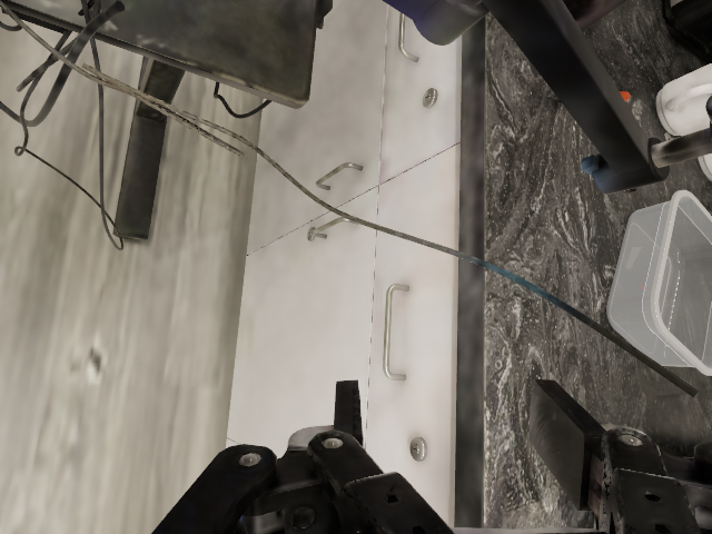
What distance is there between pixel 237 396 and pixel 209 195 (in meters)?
0.504

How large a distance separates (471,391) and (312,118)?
2.098ft

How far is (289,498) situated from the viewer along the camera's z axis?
10.9 cm

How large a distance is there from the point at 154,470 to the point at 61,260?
491 mm

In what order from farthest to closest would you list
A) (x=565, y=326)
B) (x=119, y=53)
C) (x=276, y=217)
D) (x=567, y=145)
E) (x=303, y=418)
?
1. (x=119, y=53)
2. (x=276, y=217)
3. (x=303, y=418)
4. (x=567, y=145)
5. (x=565, y=326)

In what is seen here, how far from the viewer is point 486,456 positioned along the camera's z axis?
0.434 metres

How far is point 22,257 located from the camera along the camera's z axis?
1.022 metres

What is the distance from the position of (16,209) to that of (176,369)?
47.0 centimetres

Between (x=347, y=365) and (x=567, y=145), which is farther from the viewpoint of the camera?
(x=347, y=365)

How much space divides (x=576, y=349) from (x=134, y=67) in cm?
116.4

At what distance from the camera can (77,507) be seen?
1.004 m

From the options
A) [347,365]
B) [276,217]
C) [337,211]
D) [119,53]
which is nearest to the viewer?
[337,211]

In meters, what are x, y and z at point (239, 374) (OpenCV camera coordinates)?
(-0.246, 0.227, 1.056)

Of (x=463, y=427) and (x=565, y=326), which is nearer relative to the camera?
(x=463, y=427)

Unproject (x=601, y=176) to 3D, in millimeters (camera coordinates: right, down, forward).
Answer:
(144, -53, 294)

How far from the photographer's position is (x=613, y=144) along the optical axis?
0.854 ft

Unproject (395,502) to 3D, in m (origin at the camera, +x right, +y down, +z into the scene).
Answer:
(0.007, 0.041, 0.088)

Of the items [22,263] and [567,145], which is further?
[22,263]

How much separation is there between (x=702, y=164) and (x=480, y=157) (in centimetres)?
42.9

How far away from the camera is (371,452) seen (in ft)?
1.947

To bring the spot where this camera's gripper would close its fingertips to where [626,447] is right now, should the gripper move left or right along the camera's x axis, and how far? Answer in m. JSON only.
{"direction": "right", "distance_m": 0.033}

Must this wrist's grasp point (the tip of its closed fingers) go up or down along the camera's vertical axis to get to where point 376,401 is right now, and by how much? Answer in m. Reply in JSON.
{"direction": "down", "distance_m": 0.116}

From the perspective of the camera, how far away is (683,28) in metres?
0.727

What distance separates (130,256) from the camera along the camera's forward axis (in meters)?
1.127

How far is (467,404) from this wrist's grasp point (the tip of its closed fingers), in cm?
31.1

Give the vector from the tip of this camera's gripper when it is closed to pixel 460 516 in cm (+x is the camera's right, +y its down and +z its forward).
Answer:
(6.4, 17.7, 27.7)

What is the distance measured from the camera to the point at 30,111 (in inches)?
42.11
